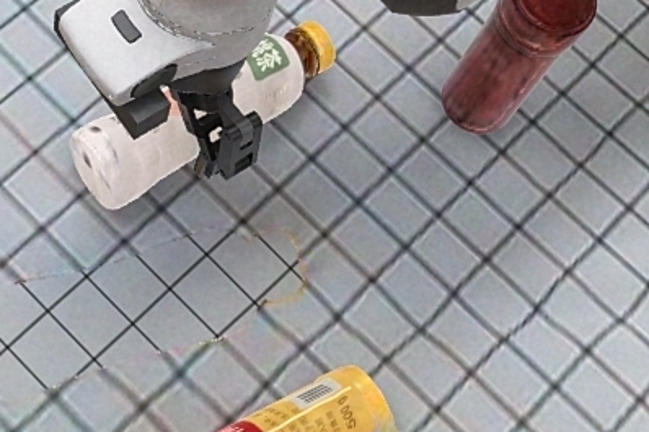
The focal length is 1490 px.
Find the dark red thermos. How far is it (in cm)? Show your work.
Pixel: (478, 85)
Edge pixels: (464, 52), (528, 96)
Apparent size = sqrt((528 - 464)**2 + (96 - 52)**2) = 78 px
True size ~ 5.6 cm
Depth = focal length * true size / apparent size = 1490 * 5.6 / 78 = 107.0 cm
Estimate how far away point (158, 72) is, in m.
0.871
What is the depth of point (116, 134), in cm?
104.9
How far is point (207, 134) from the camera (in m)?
0.997
